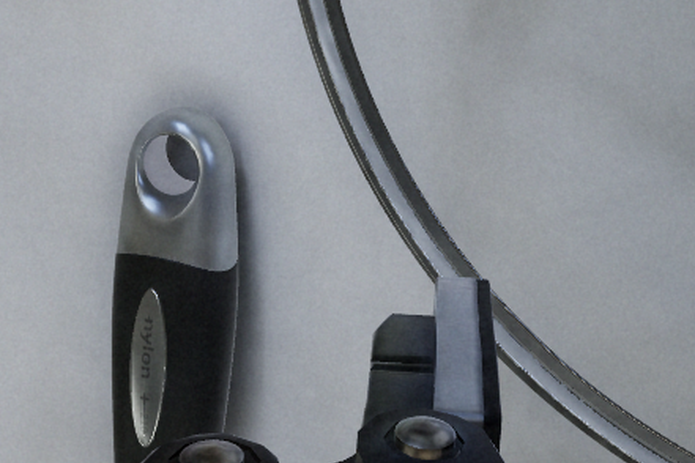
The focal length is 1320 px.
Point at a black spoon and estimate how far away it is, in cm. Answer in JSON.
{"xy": [189, 306], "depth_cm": 30.0}
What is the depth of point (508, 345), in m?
0.231
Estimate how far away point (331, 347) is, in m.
0.316
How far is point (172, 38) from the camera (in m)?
0.308
